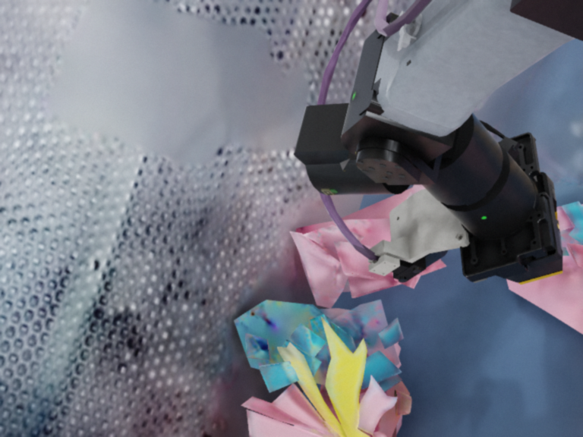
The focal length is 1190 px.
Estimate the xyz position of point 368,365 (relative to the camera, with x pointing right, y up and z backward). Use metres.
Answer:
(0.060, -0.113, -0.917)

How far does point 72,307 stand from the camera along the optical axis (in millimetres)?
899

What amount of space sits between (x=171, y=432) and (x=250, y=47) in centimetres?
33.0

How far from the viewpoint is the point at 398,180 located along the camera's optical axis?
73.5cm

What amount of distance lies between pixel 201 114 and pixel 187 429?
260 mm

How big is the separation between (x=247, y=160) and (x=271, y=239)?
0.073 metres

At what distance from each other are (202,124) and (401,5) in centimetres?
27.2

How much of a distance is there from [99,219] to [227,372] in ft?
0.603

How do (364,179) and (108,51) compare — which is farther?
(108,51)

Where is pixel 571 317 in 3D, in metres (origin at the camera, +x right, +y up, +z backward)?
(0.212, -0.075, -0.899)

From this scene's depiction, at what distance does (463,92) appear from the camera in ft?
2.146

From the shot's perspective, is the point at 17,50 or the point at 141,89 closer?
the point at 17,50

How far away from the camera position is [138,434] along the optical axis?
3.091 ft

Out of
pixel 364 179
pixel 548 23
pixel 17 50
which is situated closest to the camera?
pixel 548 23

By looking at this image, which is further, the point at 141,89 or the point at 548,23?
the point at 141,89

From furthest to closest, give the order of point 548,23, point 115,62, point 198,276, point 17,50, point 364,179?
point 198,276, point 115,62, point 17,50, point 364,179, point 548,23

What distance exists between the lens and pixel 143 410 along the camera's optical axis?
946mm

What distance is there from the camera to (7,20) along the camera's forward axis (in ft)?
2.816

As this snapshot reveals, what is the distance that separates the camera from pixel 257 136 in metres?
1.023

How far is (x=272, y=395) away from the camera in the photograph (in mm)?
1039

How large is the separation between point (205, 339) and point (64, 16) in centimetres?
28.8

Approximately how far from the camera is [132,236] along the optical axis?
93.6 cm

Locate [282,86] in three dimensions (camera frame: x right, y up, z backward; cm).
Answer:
(-0.8, 11.5, -104.1)
